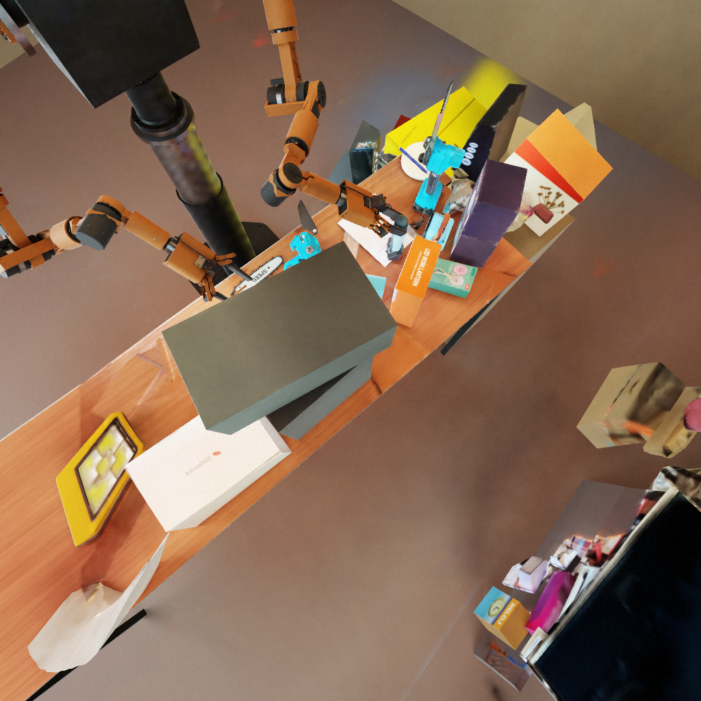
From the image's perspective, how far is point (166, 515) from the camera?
0.81 meters

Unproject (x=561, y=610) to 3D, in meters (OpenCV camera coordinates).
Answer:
(0.735, 0.909, 1.334)

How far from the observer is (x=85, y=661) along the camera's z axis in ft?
2.33

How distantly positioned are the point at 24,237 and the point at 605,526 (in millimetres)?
2058

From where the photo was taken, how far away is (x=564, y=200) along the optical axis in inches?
44.73

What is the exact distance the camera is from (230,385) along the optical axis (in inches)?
24.64

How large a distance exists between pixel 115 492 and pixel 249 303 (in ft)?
2.22

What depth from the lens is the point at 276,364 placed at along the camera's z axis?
2.085 ft

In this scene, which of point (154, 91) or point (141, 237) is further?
point (154, 91)

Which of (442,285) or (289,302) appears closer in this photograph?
(289,302)

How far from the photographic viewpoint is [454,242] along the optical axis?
3.914 ft

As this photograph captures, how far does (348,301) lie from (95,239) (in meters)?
0.51

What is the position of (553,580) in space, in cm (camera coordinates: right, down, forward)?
(75.9, 85.9, 142.9)

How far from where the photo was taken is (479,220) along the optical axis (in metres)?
1.00

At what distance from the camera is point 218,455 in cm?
83.7

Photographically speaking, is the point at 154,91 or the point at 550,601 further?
the point at 550,601

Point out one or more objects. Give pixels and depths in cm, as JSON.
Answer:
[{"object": "dark purple box", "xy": [502, 192], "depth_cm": 94.7}, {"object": "white bag", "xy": [64, 649], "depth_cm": 81.7}, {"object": "yellow work lamp", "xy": [107, 454], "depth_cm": 99.6}]

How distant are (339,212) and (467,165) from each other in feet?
2.24
